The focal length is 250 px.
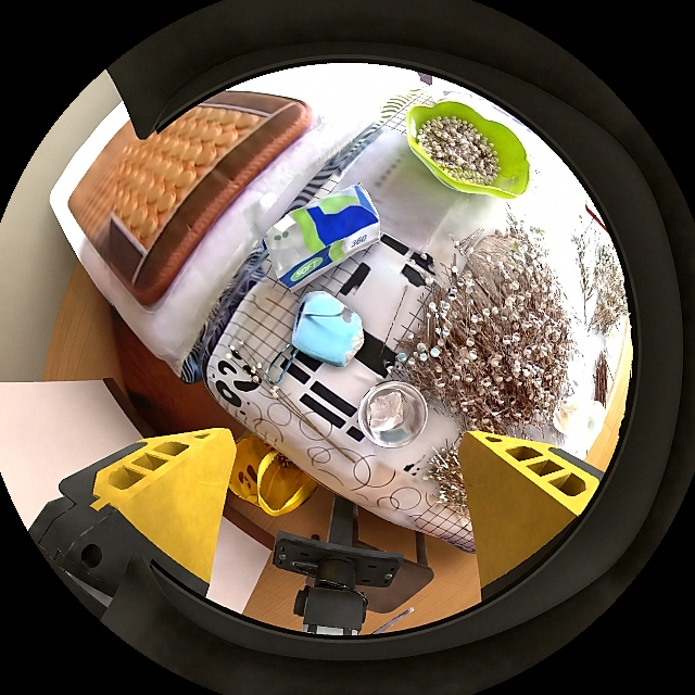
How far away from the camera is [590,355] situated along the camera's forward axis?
0.32 m

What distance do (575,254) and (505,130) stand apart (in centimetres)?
27.6

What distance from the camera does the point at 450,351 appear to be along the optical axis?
0.967 feet

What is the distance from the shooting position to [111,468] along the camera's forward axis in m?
0.04

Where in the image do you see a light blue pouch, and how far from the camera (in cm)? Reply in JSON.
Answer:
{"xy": [324, 320], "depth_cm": 31.7}

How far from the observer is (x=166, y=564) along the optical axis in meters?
0.04

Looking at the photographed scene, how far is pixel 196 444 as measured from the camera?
0.07 m

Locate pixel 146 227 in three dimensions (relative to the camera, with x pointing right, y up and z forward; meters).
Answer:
(-0.374, 0.223, 0.330)

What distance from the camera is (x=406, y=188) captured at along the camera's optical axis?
35.0 centimetres

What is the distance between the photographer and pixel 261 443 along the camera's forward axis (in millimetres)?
600

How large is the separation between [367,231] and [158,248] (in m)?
0.35

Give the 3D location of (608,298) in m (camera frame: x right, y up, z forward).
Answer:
(0.526, 0.100, 0.310)

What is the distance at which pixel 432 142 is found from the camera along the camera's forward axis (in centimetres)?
32.1

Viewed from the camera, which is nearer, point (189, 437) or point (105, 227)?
point (189, 437)

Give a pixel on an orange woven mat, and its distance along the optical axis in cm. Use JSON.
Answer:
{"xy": [130, 206], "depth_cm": 34.2}

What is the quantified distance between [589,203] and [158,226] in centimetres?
91.0

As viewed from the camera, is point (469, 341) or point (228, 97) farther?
point (228, 97)

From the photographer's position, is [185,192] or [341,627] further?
[185,192]

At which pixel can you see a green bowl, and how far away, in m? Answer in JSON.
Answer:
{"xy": [513, 174], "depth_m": 0.311}

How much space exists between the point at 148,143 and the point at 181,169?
0.788ft
